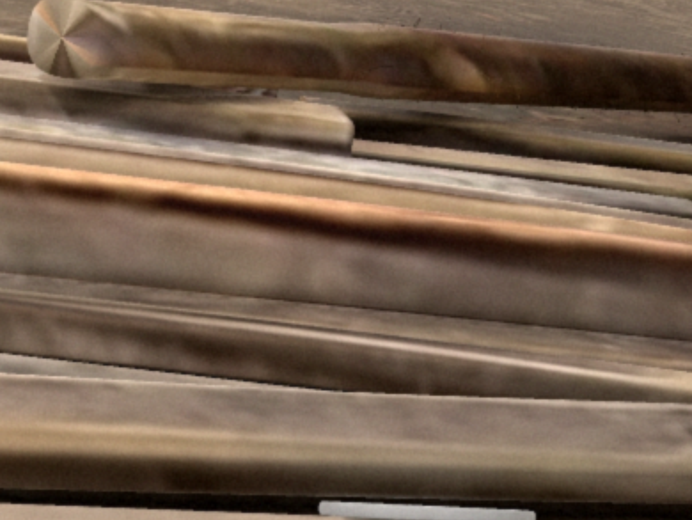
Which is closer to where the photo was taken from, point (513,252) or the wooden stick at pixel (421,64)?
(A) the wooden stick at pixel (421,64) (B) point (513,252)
B
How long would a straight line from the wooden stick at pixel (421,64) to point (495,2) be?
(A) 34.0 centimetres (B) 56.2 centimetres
B
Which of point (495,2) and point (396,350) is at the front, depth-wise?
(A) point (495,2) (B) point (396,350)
B
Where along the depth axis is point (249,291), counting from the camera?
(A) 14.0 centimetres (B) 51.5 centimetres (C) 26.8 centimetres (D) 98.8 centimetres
C
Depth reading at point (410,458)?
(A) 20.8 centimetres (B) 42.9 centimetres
A
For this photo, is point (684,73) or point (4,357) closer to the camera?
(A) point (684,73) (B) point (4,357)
B
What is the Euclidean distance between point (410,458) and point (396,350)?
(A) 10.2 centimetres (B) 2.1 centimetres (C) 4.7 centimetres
C
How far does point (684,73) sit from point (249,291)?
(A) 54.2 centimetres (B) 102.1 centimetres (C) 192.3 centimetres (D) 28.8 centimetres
D
